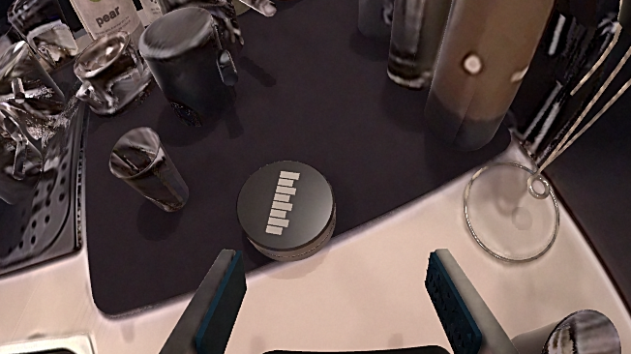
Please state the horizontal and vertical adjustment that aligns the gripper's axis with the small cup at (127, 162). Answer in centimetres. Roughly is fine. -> left by 15 centimetres / up by 2 centimetres
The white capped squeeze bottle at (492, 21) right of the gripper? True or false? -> true
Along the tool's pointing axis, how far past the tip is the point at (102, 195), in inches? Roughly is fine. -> ~5 inches
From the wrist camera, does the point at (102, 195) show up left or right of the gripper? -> left
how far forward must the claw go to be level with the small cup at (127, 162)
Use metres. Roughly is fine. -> ~0.09 metres
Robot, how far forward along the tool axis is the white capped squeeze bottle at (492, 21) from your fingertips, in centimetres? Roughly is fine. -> ~6 centimetres
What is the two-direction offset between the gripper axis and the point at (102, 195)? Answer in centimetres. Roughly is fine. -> left by 21 centimetres / down by 2 centimetres
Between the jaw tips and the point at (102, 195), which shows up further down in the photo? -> the jaw tips
